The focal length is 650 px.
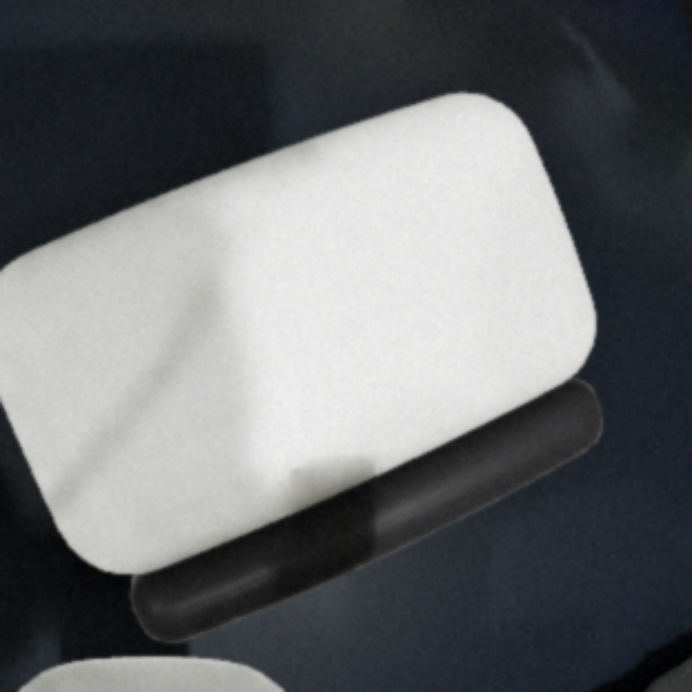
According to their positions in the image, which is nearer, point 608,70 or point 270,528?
point 270,528

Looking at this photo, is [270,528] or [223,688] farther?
[270,528]

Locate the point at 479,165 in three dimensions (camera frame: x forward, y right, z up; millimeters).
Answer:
(172, 38, 49)

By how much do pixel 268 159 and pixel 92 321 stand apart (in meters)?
0.063

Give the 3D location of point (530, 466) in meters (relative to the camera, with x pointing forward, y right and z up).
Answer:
(0.185, 0.055, -0.033)

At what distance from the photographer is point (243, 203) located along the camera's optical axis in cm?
15.6

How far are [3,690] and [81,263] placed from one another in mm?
156

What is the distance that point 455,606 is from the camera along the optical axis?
0.227 m

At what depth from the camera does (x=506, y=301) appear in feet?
0.571

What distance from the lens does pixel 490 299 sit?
0.173 metres

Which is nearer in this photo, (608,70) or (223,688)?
(223,688)

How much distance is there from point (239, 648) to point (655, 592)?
0.185 m

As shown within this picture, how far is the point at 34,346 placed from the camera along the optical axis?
140 mm

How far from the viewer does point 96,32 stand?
190 millimetres

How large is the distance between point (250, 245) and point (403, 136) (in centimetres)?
5.3

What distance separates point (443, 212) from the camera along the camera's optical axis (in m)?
0.169

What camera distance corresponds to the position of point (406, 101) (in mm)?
220

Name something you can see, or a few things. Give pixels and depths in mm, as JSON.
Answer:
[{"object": "white rounded block", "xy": [390, 270], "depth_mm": 164}]
